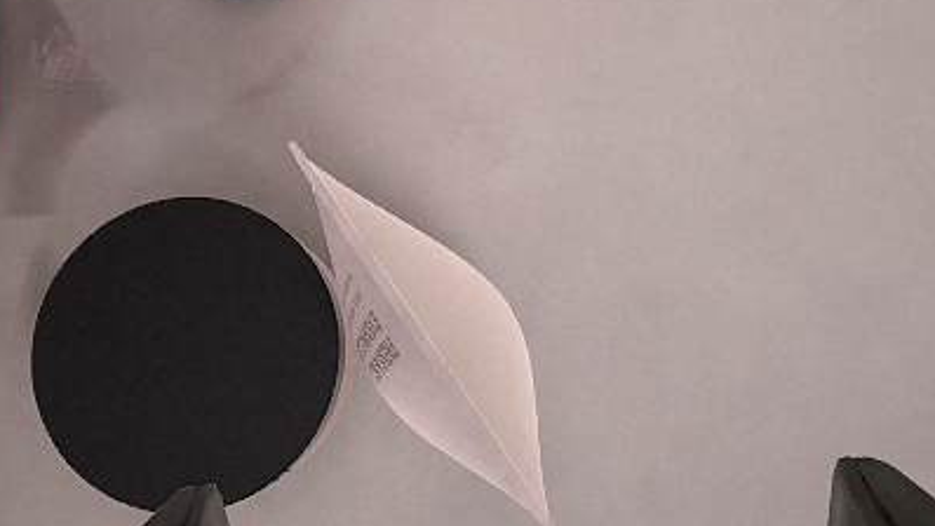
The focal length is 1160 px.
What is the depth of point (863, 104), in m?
0.354
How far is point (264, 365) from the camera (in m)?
0.296
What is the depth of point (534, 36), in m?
0.363
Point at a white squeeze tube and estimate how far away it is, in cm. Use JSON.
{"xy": [459, 367], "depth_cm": 19.1}
